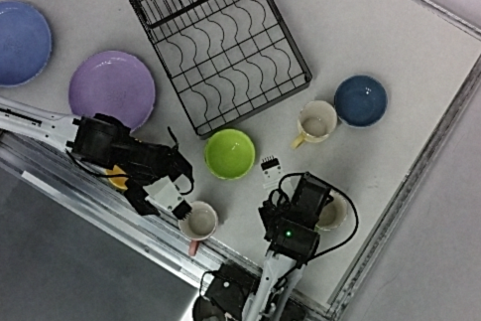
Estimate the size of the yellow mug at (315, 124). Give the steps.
Actual size ≈ 9.0 cm
Edge pixels: (311, 141), (323, 100)
Apparent size = sqrt((323 - 311)^2 + (141 - 100)^2) = 43 px
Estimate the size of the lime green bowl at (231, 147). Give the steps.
Actual size ≈ 11.1 cm
Edge pixels: (229, 129), (229, 179)
Apparent size = 179 - 129 = 50 px
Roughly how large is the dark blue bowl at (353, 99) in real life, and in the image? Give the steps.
Actual size ≈ 11.7 cm
Edge pixels: (360, 74), (360, 128)
Apparent size = 128 - 74 = 54 px
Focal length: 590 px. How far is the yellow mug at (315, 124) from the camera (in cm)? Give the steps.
Depth = focal length * actual size / apparent size = 590 * 9.0 / 43 = 123.5 cm
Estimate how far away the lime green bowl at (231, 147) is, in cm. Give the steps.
Depth = focal length * actual size / apparent size = 590 * 11.1 / 50 = 131.0 cm
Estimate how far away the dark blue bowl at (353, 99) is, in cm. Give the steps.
Depth = focal length * actual size / apparent size = 590 * 11.7 / 54 = 127.8 cm
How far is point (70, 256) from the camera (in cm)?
133.6
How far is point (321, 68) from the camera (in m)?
1.34
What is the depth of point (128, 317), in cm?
132.6
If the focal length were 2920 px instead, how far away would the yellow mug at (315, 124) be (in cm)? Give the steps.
Depth = focal length * actual size / apparent size = 2920 * 9.0 / 43 = 611.2 cm
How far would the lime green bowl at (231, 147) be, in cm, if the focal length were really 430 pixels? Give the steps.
Depth = focal length * actual size / apparent size = 430 * 11.1 / 50 = 95.5 cm
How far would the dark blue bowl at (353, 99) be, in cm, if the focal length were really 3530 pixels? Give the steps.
Depth = focal length * actual size / apparent size = 3530 * 11.7 / 54 = 764.8 cm
